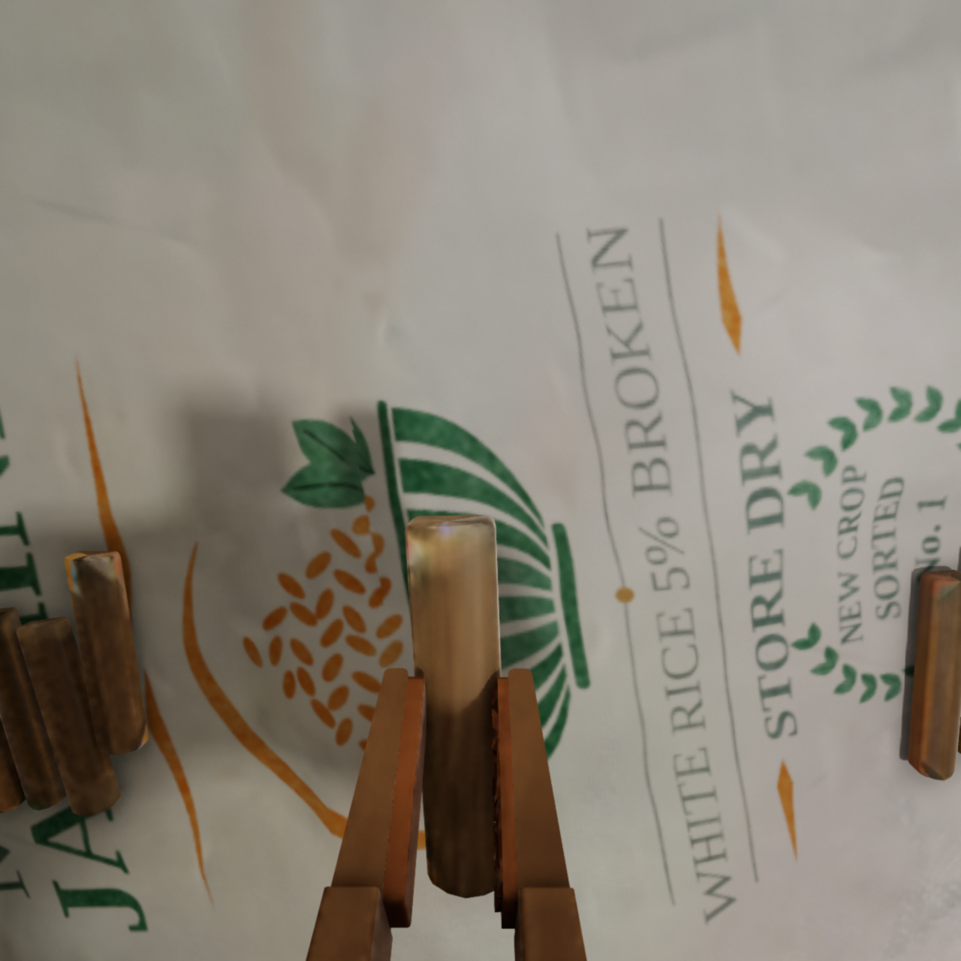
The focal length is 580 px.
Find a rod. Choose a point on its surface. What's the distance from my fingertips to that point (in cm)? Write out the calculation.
Where the fingertips would meet: at (458, 693), depth ≈ 10.9 cm
Rod: at (85, 774), depth ≈ 21.1 cm
Forward = object depth - fingertip depth = 21.1 - 10.9 = 10.2 cm
Right of the fingertips ≈ -14.1 cm
Down from the fingertips ≈ 6.7 cm
Distance = √(forward² + right² + down²) = √(10.2² + (-14.1)² + 6.7²) = 18.6 cm
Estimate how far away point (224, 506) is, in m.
0.195
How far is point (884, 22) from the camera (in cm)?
15.0
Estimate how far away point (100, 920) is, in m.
0.230
